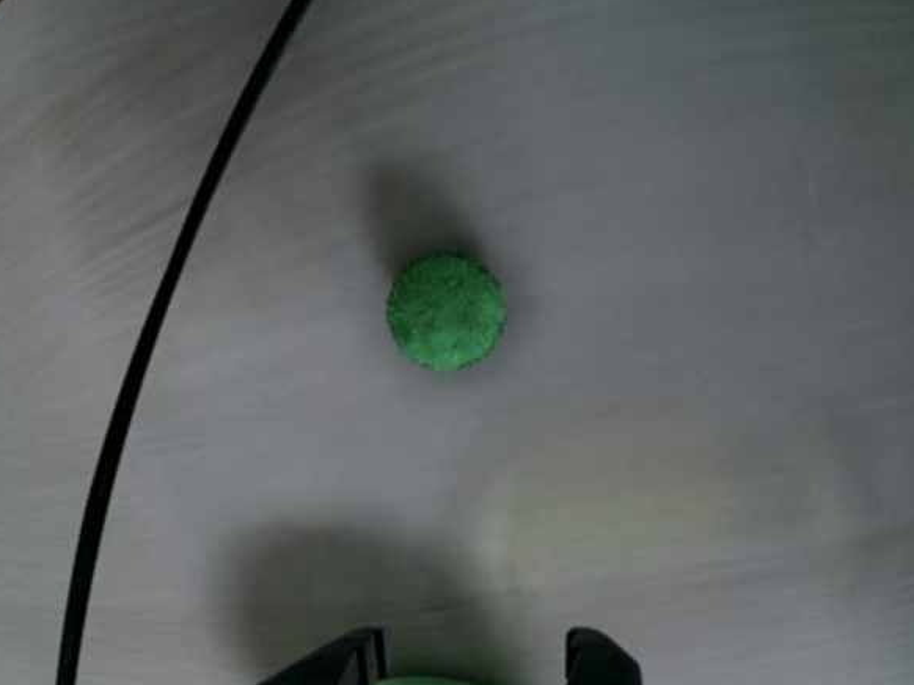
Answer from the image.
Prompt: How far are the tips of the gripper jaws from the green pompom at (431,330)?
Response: Roughly 0.067 m.

